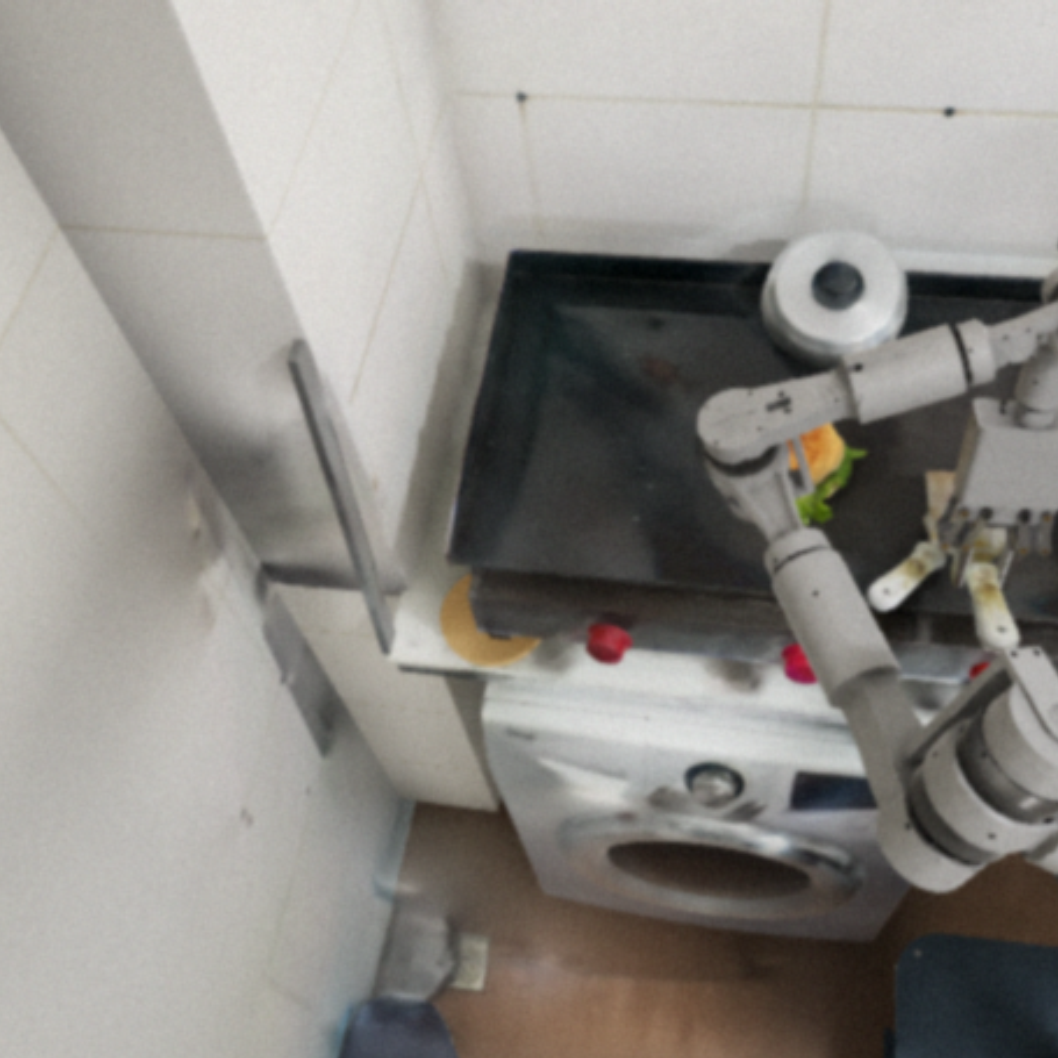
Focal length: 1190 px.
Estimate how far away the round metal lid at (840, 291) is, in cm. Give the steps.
Real span ≈ 17.2 cm
Opposite edges: (767, 328), (899, 262)
Span in the image = sqrt((899 - 767)^2 + (328 - 262)^2) = 148 px
Depth = focal length * real span / span in the image = 1190 * 17.2 / 148 = 138.3 cm
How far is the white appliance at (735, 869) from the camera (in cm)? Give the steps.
Real span ≈ 43.8 cm
Opposite edges: (558, 844), (863, 888)
Span in the image = sqrt((863 - 558)^2 + (888 - 844)^2) = 308 px
Depth = focal length * real span / span in the image = 1190 * 43.8 / 308 = 169.2 cm
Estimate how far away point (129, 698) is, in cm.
126.0
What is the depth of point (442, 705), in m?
1.896
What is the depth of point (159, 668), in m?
1.319
